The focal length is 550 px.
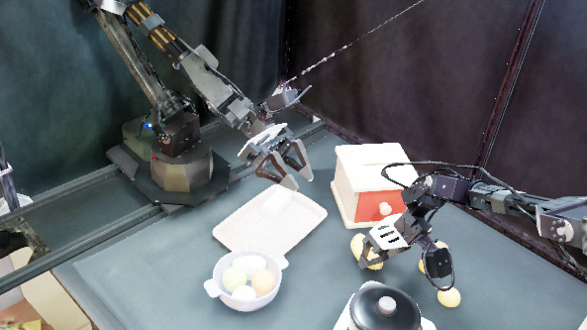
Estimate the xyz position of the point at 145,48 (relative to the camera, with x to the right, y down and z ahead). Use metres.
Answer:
(-0.331, -0.261, 1.230)

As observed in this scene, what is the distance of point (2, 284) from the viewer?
37.38 inches

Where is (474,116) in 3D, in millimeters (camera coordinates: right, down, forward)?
(378, -101, 1144)

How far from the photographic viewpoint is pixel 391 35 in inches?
47.90

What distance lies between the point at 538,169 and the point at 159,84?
779mm

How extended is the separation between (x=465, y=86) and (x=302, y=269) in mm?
501

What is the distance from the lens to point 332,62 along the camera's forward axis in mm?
1379

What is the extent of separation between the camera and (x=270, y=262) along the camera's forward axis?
1.004 m

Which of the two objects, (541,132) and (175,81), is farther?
(175,81)

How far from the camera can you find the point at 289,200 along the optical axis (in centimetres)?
119.7

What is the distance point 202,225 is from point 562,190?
2.358 feet

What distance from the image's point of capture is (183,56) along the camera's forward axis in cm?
101.9

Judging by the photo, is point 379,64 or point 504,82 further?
point 379,64

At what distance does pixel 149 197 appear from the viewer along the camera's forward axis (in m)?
1.142

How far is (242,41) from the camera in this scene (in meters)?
1.341

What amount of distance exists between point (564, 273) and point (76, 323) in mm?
1473

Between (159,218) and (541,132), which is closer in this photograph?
(541,132)
